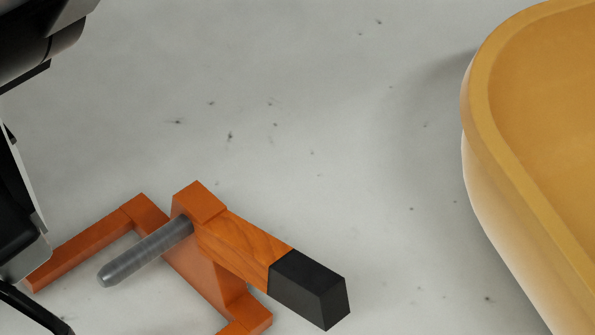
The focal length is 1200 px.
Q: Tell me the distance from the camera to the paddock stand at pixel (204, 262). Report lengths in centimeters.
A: 37.2 centimeters
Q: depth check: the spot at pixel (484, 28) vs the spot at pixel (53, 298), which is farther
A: the spot at pixel (484, 28)
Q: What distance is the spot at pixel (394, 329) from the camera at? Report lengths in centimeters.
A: 38.5 centimeters
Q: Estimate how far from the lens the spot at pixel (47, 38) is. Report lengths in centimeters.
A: 21.3 centimeters
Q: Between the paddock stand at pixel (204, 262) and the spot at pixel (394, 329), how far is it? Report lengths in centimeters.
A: 6.5 centimeters
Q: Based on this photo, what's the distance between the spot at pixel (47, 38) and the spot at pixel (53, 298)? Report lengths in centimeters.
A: 18.7 centimeters
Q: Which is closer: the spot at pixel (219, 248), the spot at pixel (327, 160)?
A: the spot at pixel (219, 248)
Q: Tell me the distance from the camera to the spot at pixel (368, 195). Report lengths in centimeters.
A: 42.0 centimeters
